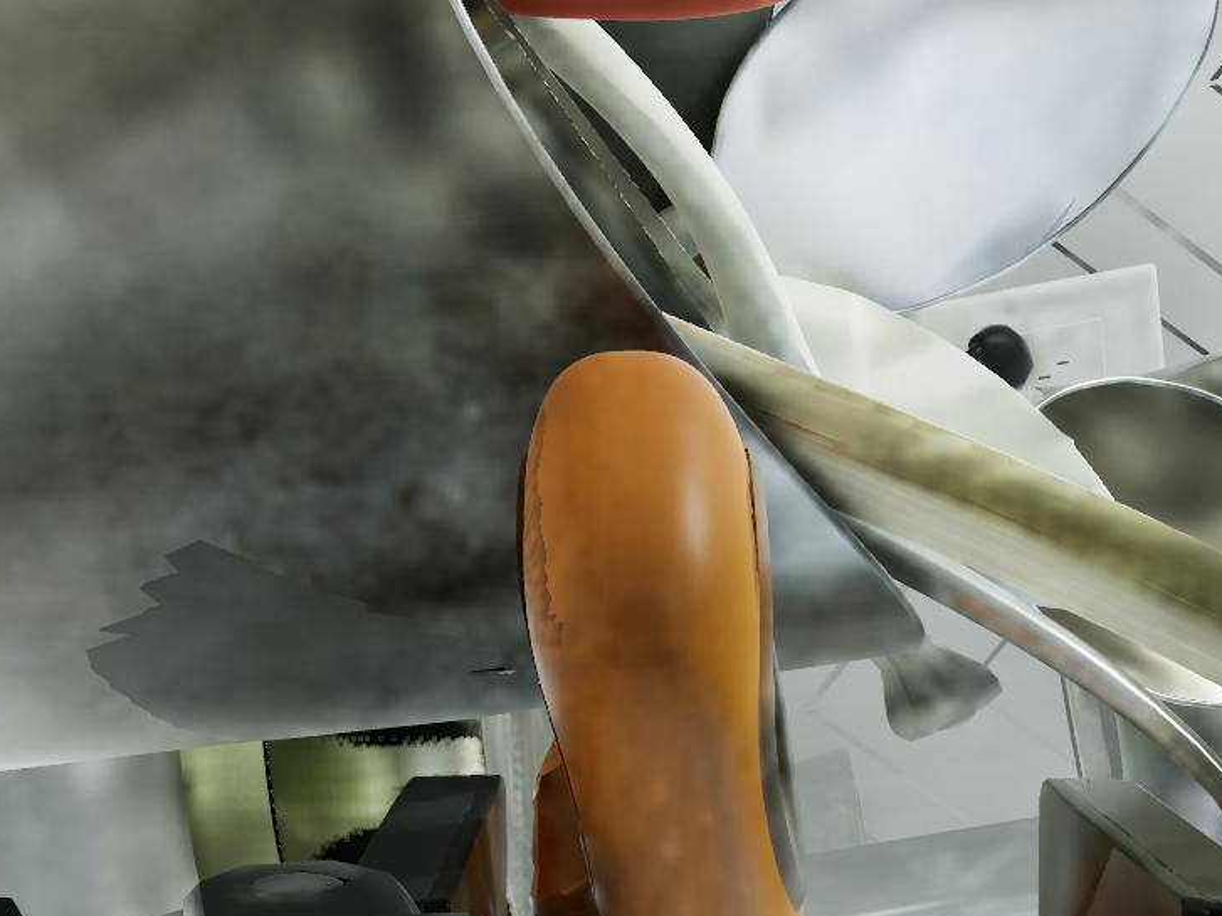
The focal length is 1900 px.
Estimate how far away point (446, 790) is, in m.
0.135
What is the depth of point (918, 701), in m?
0.342
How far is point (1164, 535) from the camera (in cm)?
14.4
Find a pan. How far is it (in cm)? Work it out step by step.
Position in the image: (624, 468)
Opposite edges: (534, 666), (776, 657)
Apparent size = sqrt((776 - 534)^2 + (666 - 657)^2) = 242 px
True size ≈ 1.5 cm
Distance from the camera = focal length * true size / apparent size = 1900 * 1.5 / 242 = 11.8 cm
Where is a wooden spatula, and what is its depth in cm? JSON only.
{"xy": [1219, 624], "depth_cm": 14.3}
